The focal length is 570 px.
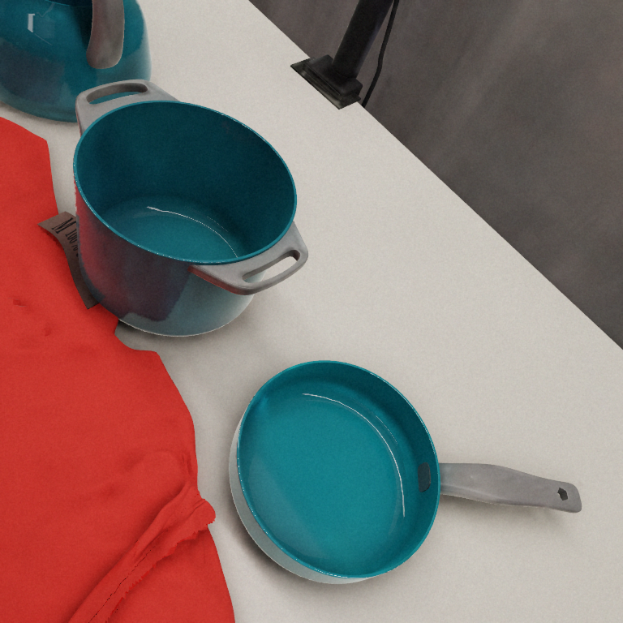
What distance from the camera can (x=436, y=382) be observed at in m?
0.380

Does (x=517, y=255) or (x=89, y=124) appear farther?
(x=517, y=255)

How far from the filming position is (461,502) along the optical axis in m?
0.337

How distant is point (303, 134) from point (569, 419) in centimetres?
30.3

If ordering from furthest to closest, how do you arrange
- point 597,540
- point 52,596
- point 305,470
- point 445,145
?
point 445,145 > point 597,540 > point 305,470 > point 52,596

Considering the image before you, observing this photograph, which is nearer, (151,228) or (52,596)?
(52,596)

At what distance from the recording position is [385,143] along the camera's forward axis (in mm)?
508

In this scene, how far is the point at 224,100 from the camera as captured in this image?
46.5 cm

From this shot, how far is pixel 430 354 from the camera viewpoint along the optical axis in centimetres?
39.1

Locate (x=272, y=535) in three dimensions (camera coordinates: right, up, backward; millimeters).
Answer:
(-20, -114, -288)

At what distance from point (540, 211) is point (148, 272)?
1.402ft

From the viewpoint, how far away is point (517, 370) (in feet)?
1.349

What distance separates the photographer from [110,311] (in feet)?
1.031

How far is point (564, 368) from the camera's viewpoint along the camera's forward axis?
16.88 inches

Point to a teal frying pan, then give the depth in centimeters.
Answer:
(339, 457), 32.4 centimeters

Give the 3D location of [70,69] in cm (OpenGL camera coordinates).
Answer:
(-15.5, 15.5, -36.4)

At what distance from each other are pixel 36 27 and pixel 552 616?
459mm

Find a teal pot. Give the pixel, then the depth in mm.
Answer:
[161,159], 348 mm

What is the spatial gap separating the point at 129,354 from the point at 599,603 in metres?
0.306
